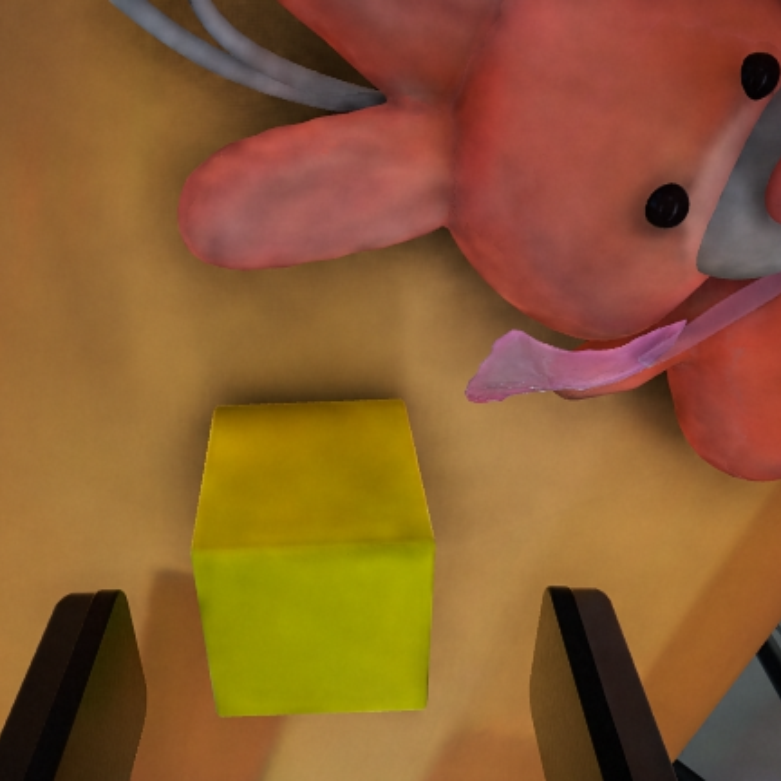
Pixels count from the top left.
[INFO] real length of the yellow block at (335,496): 4.0 cm
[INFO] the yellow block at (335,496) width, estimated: 2.6 cm
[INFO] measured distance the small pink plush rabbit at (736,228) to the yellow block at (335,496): 5.0 cm
